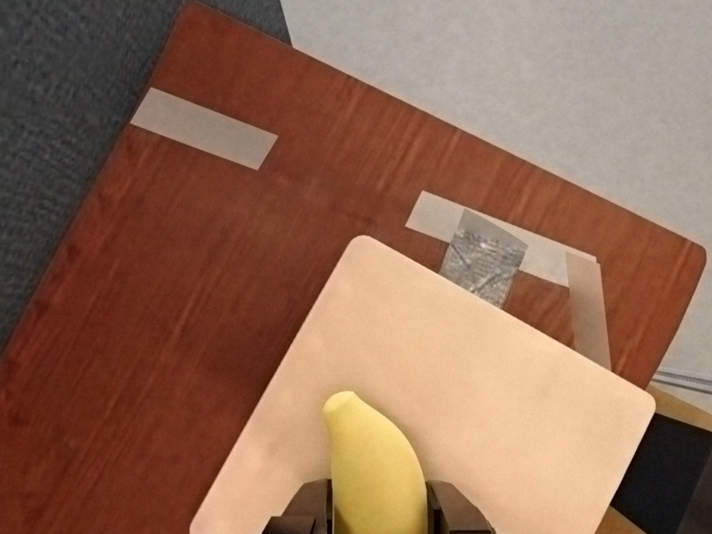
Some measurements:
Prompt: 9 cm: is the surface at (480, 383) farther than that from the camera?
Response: yes

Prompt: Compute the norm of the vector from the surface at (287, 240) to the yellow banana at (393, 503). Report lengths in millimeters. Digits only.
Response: 194

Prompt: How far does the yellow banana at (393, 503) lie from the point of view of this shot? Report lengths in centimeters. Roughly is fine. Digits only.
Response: 13

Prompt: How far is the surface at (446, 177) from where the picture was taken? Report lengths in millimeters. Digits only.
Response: 296

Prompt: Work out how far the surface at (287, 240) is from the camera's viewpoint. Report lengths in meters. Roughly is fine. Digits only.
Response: 0.29

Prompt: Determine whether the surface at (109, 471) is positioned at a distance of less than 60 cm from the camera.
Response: yes

